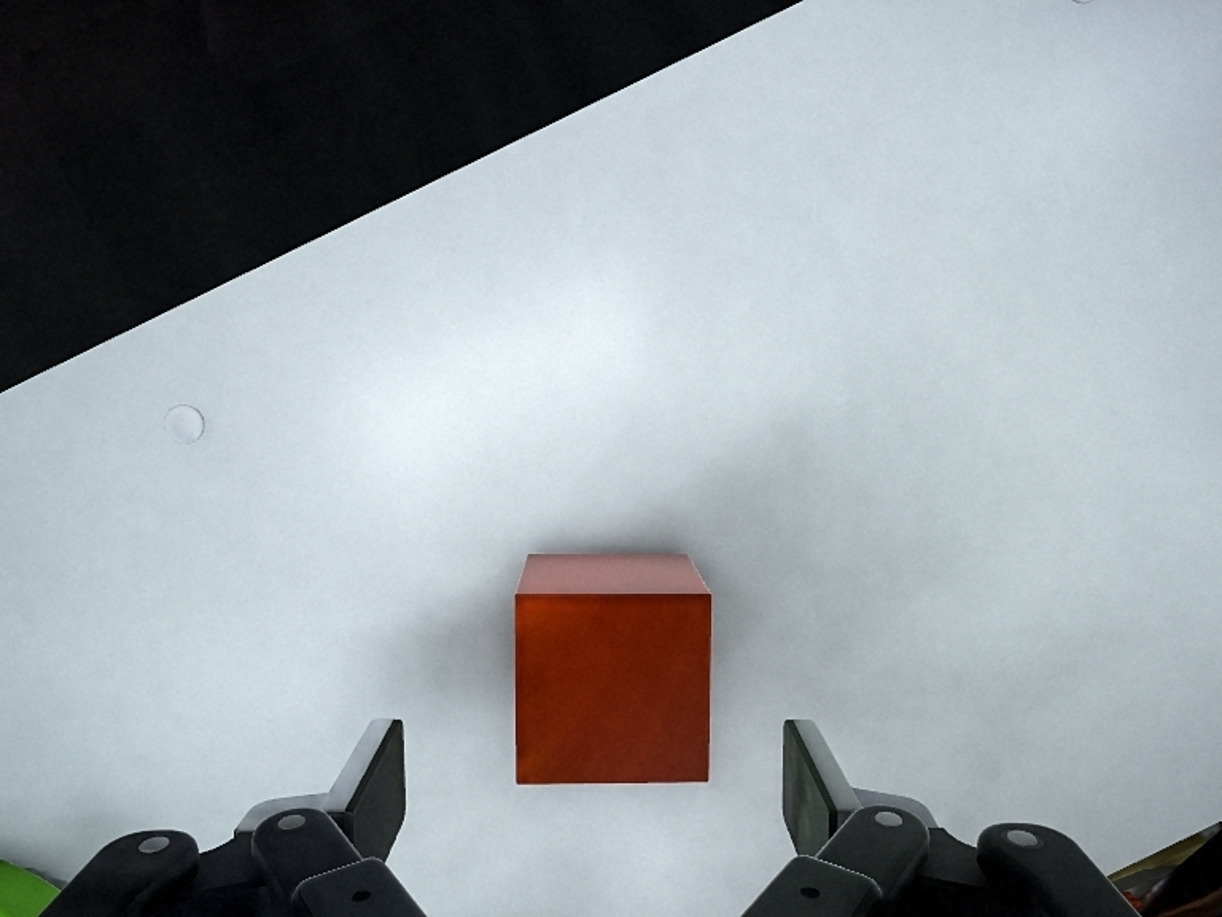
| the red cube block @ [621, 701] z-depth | 23.2 centimeters |
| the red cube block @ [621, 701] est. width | 5.1 centimeters |
